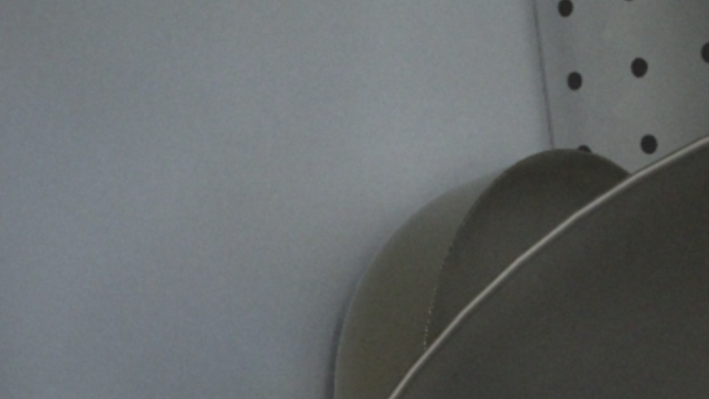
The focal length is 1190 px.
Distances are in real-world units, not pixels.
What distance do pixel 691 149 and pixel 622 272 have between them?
0.094ft

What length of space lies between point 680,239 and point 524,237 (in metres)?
0.23

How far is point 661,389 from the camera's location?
0.13 meters

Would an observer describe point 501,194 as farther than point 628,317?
Yes

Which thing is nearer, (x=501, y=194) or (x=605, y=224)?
(x=605, y=224)

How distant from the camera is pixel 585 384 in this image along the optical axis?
12.7 cm

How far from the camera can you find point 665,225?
4.34 inches

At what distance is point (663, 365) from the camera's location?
130 millimetres

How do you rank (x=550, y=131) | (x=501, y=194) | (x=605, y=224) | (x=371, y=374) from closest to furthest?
1. (x=605, y=224)
2. (x=371, y=374)
3. (x=501, y=194)
4. (x=550, y=131)

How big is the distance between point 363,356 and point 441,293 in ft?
0.19

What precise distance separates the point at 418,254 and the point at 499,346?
0.17m

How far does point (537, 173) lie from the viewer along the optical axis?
321 mm

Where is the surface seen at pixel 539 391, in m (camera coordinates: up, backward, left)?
(-0.020, -0.123, -0.019)

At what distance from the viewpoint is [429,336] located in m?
0.33

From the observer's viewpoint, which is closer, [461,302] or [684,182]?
[684,182]

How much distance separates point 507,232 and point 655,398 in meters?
0.20

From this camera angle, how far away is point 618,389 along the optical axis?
0.426 ft

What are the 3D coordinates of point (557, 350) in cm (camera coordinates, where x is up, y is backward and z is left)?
(-1.5, -12.0, -2.1)

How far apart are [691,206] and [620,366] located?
0.086 feet

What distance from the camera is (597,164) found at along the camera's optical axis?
12.49 inches

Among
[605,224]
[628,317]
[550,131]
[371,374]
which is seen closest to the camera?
[605,224]

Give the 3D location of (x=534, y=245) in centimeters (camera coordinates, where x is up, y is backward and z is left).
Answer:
(-0.3, -8.7, -1.3)

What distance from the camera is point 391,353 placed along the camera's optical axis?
10.56 inches
